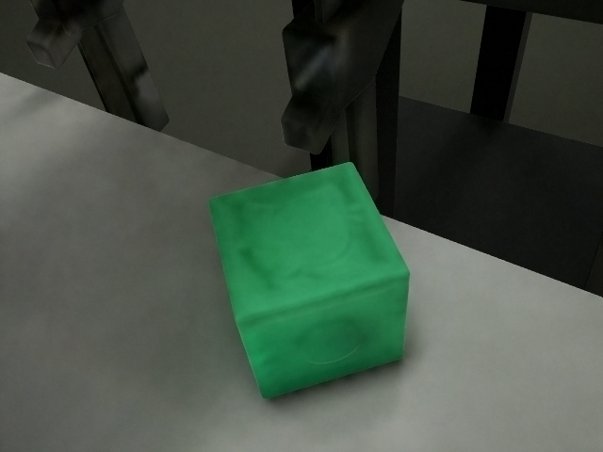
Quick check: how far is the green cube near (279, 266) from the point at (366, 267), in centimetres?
2.7
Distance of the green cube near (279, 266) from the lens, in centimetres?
16.9
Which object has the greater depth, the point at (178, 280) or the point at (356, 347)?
point at (178, 280)
